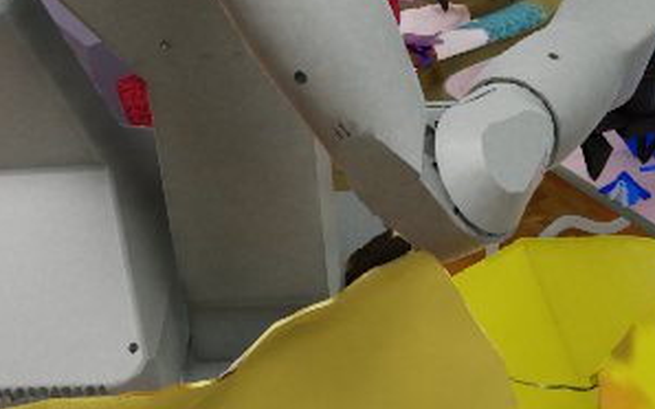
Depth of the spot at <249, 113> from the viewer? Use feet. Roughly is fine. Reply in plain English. Close to 5 feet.
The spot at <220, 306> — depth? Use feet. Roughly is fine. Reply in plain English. Maybe 5 feet.
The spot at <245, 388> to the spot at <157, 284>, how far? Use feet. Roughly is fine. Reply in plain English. ~2 feet
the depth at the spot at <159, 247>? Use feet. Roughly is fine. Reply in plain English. About 5 feet from the camera.
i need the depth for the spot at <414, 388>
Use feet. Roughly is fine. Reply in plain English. Roughly 3 feet from the viewpoint.
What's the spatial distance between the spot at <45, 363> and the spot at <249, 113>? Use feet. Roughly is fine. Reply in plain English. About 1 foot apart.
